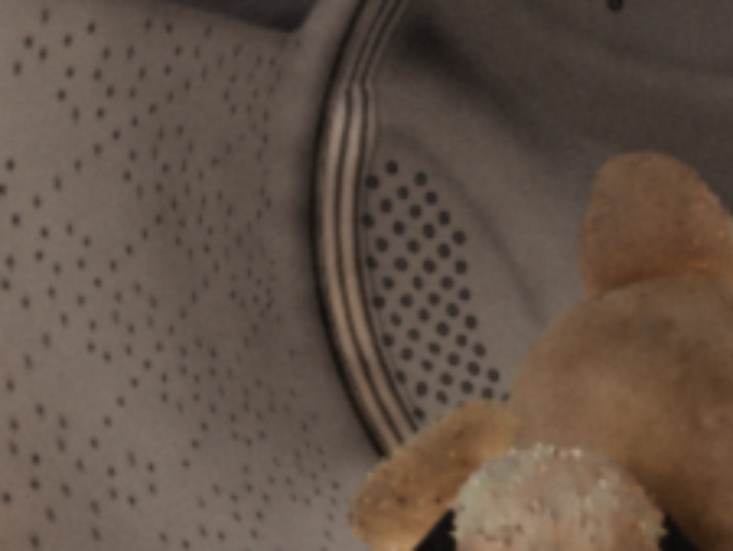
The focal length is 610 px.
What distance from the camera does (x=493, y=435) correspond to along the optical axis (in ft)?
0.442

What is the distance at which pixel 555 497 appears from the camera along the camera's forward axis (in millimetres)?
85

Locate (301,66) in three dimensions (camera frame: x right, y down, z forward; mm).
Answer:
(-25, -121, 382)

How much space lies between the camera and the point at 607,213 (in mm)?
181

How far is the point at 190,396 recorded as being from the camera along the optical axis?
36.1 cm

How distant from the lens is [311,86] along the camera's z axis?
15.59 inches

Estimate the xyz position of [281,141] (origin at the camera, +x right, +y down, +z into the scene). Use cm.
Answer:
(-3.7, -8.0, 39.7)

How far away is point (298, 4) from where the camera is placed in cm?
33.5

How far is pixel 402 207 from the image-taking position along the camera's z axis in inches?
15.90

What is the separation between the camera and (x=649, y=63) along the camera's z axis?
0.939ft

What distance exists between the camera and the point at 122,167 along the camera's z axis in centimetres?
32.7

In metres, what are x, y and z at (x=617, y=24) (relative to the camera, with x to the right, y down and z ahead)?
(0.138, -0.136, 0.298)
